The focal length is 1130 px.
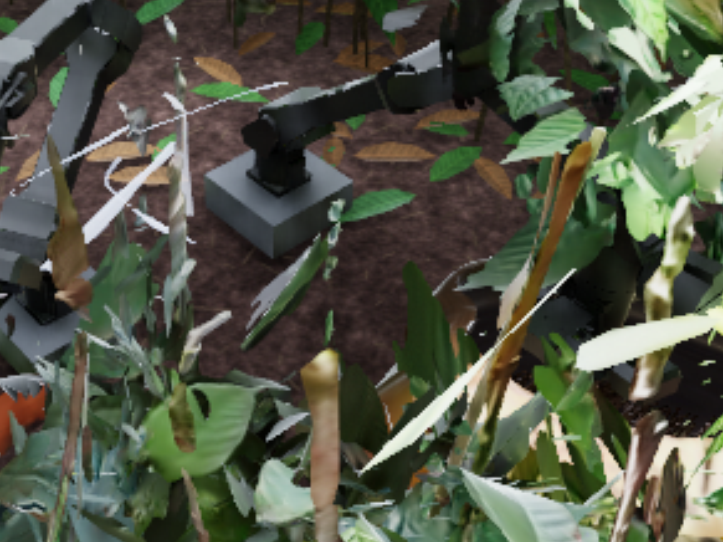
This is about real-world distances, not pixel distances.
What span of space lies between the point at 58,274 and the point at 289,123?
0.903 meters

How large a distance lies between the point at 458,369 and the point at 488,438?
0.762ft

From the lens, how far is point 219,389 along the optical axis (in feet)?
2.300

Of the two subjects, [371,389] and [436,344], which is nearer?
[371,389]

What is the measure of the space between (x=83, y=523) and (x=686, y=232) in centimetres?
41.4

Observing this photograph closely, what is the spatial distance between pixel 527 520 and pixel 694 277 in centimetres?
58.1

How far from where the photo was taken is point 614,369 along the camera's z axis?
112.3 cm

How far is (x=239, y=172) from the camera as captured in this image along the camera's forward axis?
1505 millimetres

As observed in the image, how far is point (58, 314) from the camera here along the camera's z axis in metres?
1.271

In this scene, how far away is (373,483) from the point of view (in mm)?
682

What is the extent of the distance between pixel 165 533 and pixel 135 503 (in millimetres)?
111

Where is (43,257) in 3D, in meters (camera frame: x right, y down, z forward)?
(-0.342, -0.015, 1.186)

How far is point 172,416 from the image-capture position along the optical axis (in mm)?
430

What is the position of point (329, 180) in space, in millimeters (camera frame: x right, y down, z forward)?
(-44, -120, 1505)

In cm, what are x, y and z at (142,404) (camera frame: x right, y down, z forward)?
(-13.6, 8.3, 69.6)

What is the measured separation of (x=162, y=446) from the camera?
0.659 metres

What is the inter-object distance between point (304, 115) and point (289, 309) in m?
0.622

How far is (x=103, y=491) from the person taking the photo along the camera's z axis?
2.150ft

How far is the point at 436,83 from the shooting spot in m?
1.148
